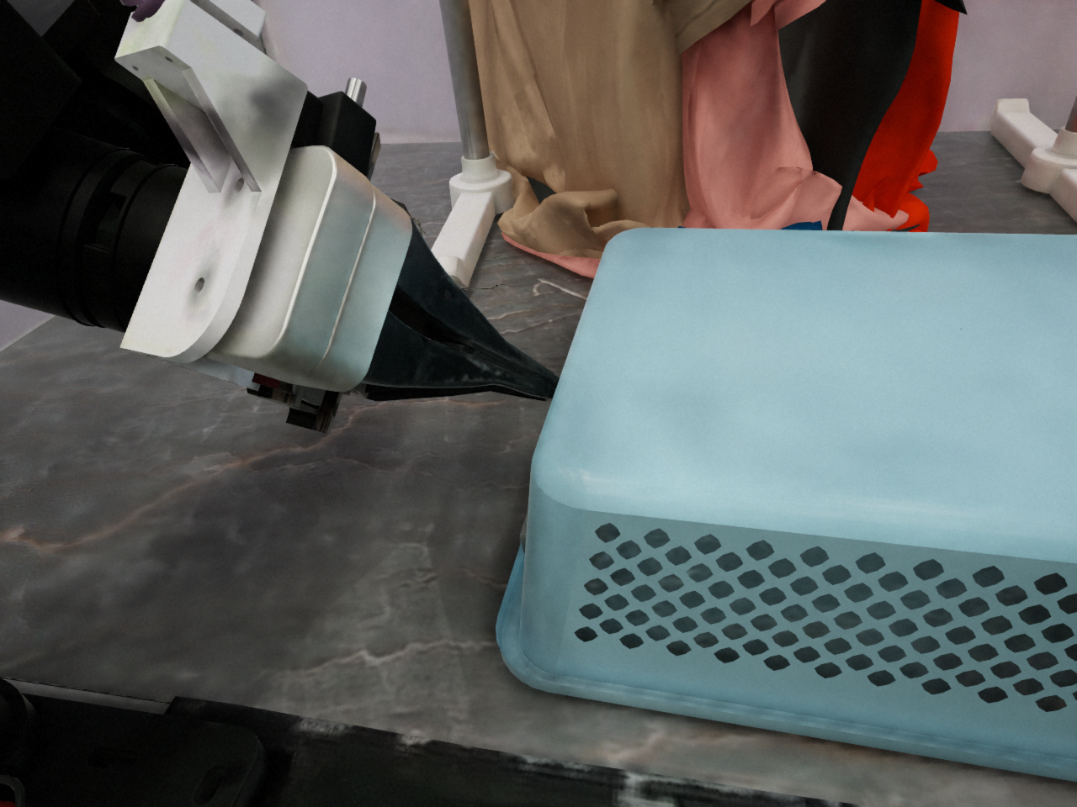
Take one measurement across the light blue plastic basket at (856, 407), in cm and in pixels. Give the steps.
True span ≈ 20.2 cm
Edges: (785, 732), (794, 230)
Span in the image = √((794 − 785)² + (732 − 230)²) = 502 px
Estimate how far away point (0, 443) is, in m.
0.37
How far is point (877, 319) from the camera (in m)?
0.24
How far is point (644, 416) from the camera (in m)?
0.20
